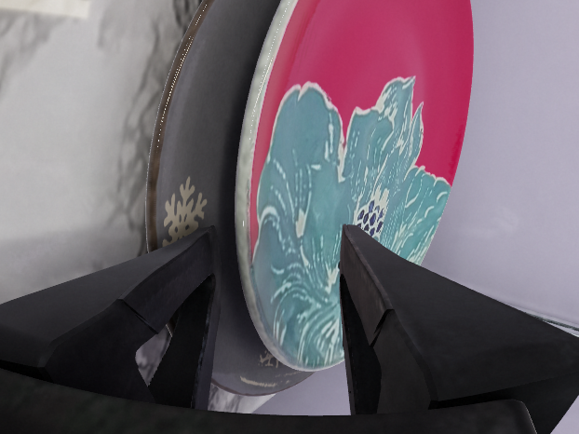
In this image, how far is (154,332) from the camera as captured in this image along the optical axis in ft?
0.217

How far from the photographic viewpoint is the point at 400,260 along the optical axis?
0.074 metres

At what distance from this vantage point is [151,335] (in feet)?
0.215

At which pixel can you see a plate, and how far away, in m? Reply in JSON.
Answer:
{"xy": [366, 128], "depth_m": 0.170}

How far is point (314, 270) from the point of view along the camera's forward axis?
169 mm

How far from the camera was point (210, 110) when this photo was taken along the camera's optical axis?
4.10 inches

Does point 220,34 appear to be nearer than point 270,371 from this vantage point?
Yes

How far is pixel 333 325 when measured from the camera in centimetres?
18.7

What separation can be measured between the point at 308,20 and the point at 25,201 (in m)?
0.090

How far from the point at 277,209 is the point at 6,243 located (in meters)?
0.080

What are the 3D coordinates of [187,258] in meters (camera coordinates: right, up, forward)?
(-0.022, -0.009, 0.083)

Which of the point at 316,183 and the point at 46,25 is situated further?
the point at 316,183

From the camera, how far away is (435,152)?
0.246m

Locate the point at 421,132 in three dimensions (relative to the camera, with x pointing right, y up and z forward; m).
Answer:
(0.079, 0.050, 0.230)

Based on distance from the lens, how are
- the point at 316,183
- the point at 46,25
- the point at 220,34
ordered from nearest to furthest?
1. the point at 46,25
2. the point at 220,34
3. the point at 316,183

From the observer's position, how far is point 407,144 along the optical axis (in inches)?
8.52

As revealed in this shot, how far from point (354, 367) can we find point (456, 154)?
0.690 feet
